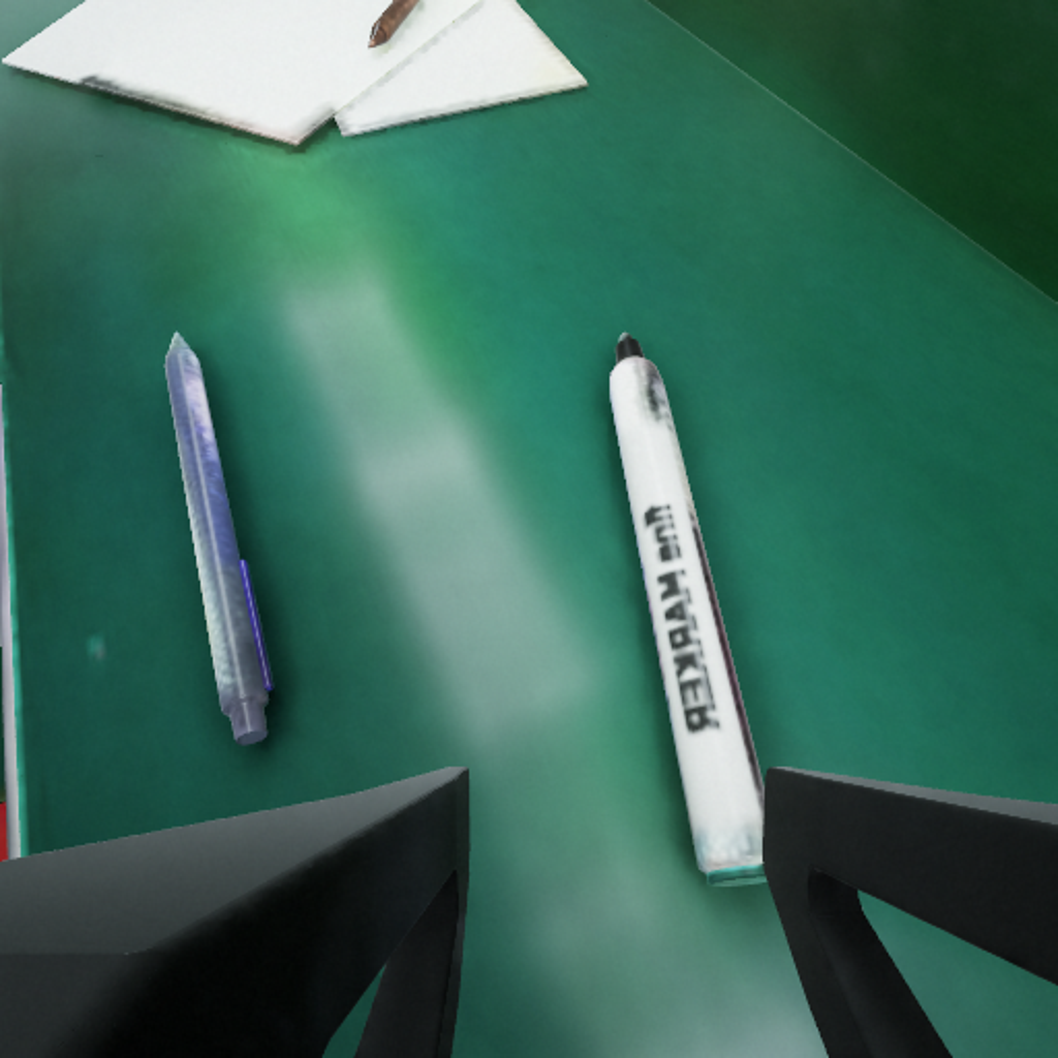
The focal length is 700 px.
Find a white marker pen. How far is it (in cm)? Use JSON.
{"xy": [639, 391], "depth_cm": 20.0}
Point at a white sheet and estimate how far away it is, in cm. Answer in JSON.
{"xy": [451, 67], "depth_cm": 34.4}
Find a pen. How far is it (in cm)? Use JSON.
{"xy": [379, 32], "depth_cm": 34.3}
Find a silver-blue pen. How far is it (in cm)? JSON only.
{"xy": [242, 707], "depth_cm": 15.8}
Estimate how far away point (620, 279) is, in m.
0.25
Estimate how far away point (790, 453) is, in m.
0.21
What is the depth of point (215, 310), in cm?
24.9
